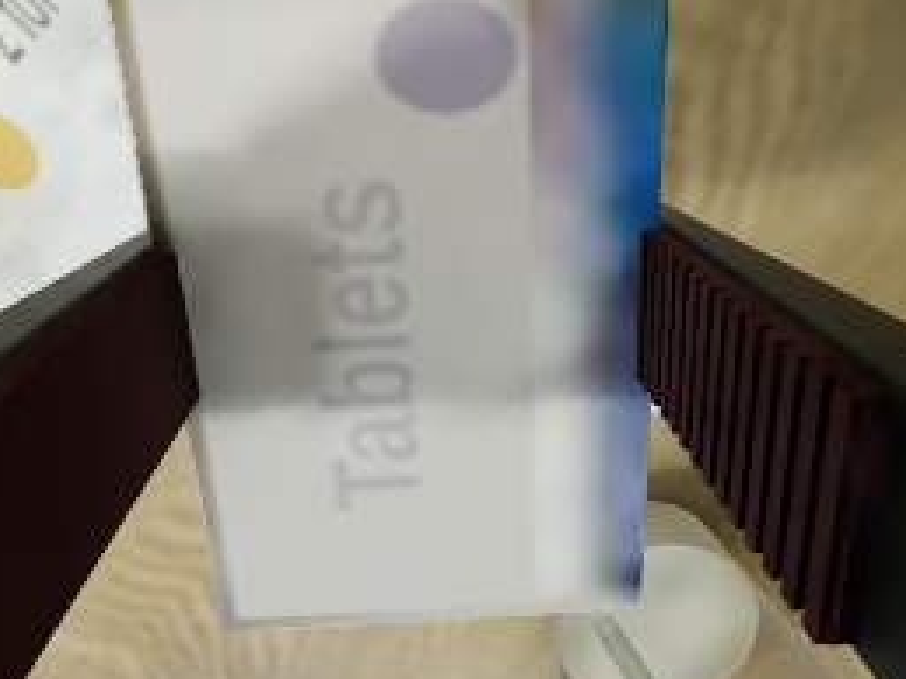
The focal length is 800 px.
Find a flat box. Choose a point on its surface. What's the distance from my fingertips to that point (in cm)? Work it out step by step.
Where the fingertips would meet: at (413, 284), depth ≈ 12.4 cm
Flat box: at (365, 225), depth ≈ 10.6 cm
Forward = object depth - fingertip depth = 10.6 - 12.4 = -1.8 cm
Right of the fingertips ≈ -0.5 cm
Down from the fingertips ≈ -0.6 cm
Total distance = sqrt(forward^2 + right^2 + down^2) = sqrt((-1.8)^2 + (-0.5)^2 + (-0.6)^2) = 2.0 cm
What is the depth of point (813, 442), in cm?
6.1
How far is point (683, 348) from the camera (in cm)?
9.3
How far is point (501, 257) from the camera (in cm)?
10.8
